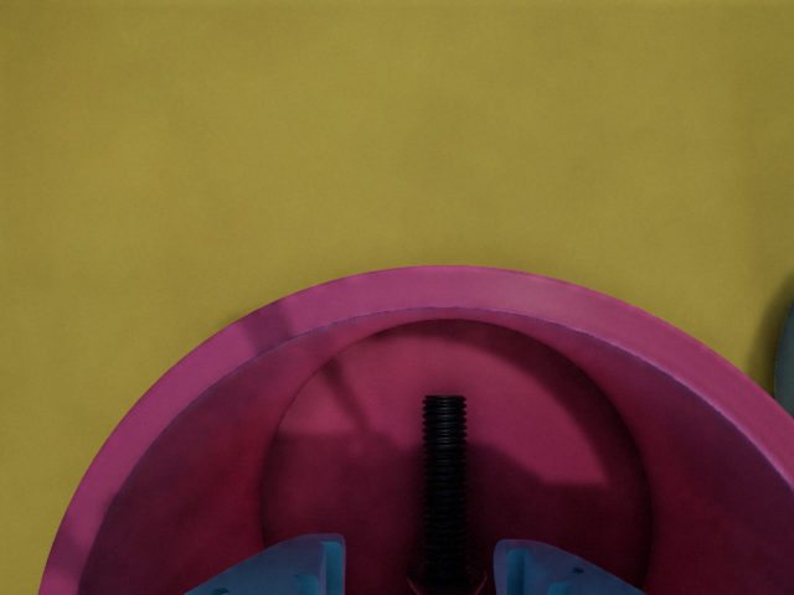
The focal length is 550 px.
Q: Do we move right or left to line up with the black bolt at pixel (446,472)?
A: Right for the black bolt at pixel (446,472).
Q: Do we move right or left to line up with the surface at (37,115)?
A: Left for the surface at (37,115).
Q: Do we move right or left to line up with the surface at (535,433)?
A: Right for the surface at (535,433).
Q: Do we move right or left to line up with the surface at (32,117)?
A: Left for the surface at (32,117).
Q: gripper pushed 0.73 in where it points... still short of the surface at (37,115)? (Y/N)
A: Y
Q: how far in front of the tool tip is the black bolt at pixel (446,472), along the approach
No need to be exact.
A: I'd say 0.02 m.
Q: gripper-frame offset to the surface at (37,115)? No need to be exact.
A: Move 0.08 m left, 0.07 m up and 0.05 m forward.
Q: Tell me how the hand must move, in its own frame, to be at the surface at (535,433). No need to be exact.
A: The fingertips will meet the surface at (535,433) after a gripper-frame move of 0.03 m right, 0.01 m up and 0.03 m forward.
